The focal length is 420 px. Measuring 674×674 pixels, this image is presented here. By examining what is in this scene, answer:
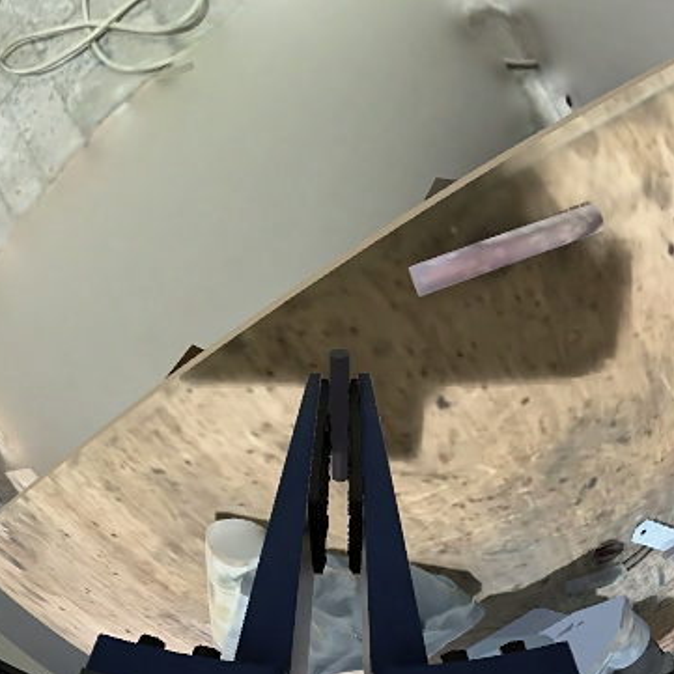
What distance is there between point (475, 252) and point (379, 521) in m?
0.091

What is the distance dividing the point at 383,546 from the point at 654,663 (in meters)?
0.341

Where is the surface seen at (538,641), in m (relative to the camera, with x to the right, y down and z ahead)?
(0.117, 0.181, 0.181)

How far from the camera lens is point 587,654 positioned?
148 millimetres

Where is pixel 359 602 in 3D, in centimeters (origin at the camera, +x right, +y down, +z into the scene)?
(1.0, 13.3, 18.1)

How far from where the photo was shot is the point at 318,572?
83 mm

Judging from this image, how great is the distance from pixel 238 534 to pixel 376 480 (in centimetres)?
14.2

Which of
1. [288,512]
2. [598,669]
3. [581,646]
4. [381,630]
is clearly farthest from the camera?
[581,646]

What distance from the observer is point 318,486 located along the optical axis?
0.260 feet

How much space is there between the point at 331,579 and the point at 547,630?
14.9cm

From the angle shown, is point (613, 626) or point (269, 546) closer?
point (269, 546)

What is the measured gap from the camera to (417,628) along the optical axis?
0.049 m

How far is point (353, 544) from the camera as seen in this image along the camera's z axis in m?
0.079

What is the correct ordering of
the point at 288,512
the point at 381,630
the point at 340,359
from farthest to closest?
the point at 340,359 → the point at 288,512 → the point at 381,630

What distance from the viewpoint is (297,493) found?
76 mm

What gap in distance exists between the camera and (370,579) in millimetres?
57

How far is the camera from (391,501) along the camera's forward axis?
0.074 metres

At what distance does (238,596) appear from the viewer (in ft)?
0.573

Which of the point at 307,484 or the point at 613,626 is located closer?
the point at 307,484

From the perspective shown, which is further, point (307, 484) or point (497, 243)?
point (497, 243)

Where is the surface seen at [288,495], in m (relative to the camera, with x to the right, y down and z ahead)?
(-0.009, 0.030, 0.076)

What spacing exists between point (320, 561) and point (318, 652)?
0.167m

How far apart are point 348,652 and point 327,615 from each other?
0.110 feet
